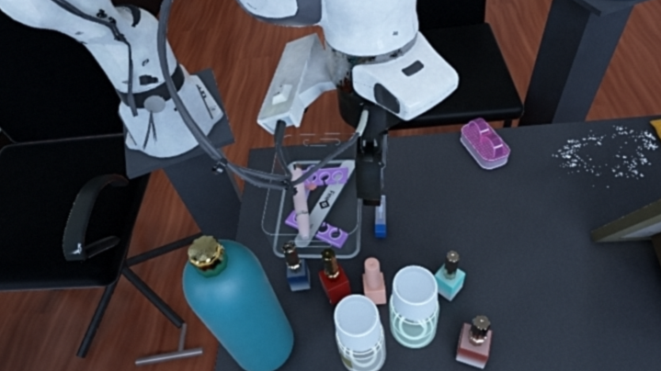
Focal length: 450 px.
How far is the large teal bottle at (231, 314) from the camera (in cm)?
43.8
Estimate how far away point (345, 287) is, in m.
0.568
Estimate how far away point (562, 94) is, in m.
1.125
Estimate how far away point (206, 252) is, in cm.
39.1
